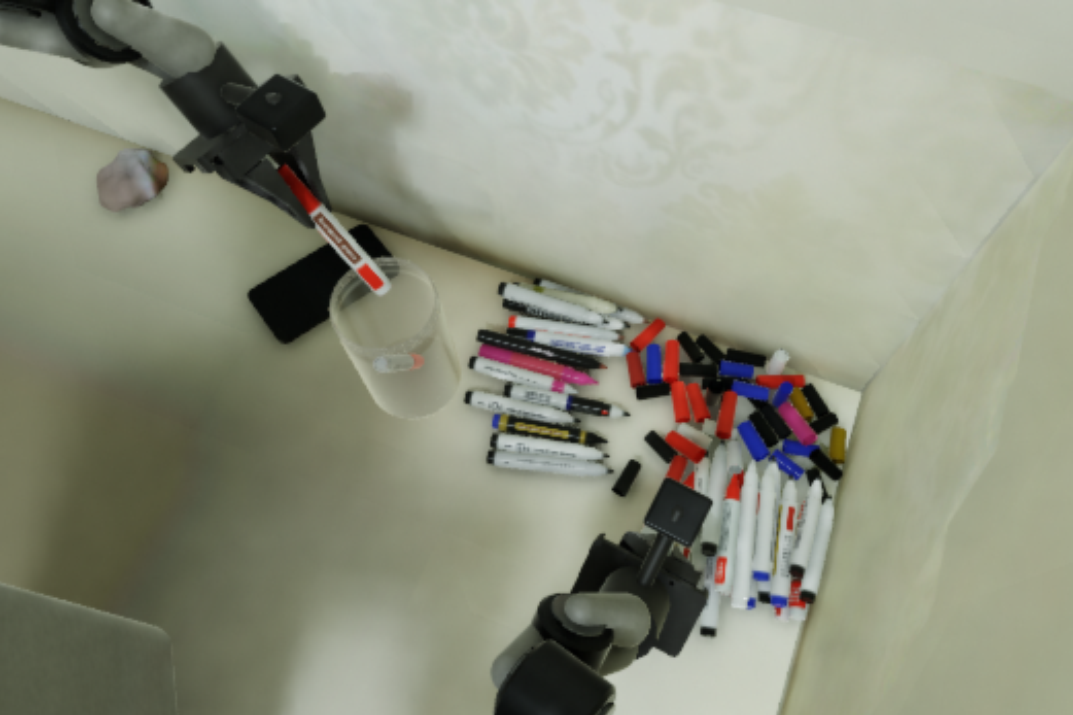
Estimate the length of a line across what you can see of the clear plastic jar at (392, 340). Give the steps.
True span ≈ 9.5 cm
Edge pixels: (352, 361), (444, 315)
Apparent span = √((444 - 352)² + (361 - 315)²) = 103 px
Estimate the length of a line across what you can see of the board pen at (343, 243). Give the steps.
True span ≈ 9.2 cm
Edge pixels: (313, 209), (386, 292)
Apparent span = √((386 - 313)² + (292 - 209)²) = 111 px
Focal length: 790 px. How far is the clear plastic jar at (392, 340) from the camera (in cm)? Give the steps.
Distance = focal length × true span / apparent span = 790 × 9.5 / 103 = 72.9 cm
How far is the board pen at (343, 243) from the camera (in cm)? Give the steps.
Distance = focal length × true span / apparent span = 790 × 9.2 / 111 = 65.5 cm
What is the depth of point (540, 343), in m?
0.88
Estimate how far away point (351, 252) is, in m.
0.67
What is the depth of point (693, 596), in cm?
63.4
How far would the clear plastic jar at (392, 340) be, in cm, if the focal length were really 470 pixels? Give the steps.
Distance = focal length × true span / apparent span = 470 × 9.5 / 103 = 43.3 cm
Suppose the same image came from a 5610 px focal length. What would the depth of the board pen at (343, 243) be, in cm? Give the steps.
Distance = focal length × true span / apparent span = 5610 × 9.2 / 111 = 465.0 cm
